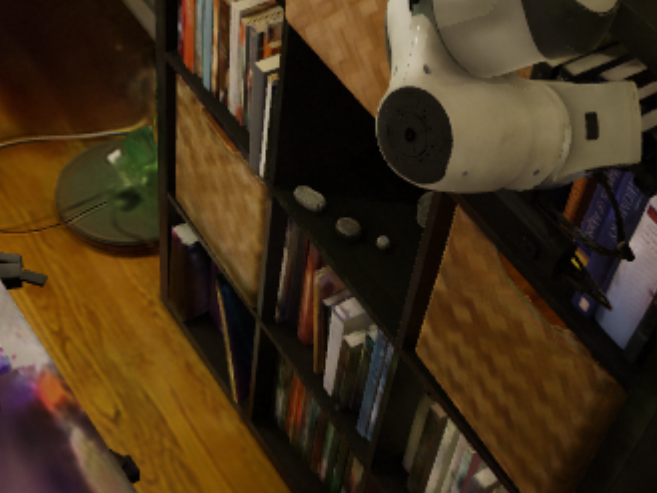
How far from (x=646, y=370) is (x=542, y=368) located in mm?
194

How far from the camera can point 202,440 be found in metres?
2.347

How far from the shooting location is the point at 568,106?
0.886 m

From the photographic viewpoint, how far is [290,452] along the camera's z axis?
2304 mm

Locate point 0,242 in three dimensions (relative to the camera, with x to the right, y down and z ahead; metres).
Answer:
(-0.735, -0.008, 2.624)

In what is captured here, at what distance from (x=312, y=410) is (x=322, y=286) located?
0.367 meters

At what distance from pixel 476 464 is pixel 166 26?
0.878m

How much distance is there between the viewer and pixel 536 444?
4.635 feet

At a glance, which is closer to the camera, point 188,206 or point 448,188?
point 448,188

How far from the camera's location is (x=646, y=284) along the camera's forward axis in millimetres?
1149

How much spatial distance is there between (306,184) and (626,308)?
731mm

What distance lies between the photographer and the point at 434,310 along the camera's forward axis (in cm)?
152.6

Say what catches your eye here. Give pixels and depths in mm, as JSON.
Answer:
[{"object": "woven basket drawer", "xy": [206, 162], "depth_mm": 2021}]

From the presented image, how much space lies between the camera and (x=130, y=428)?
2349mm

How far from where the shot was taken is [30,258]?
2.603 metres

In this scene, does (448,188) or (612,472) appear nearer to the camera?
(448,188)

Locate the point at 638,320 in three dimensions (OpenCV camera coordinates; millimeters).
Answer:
(322, 77, 1184)
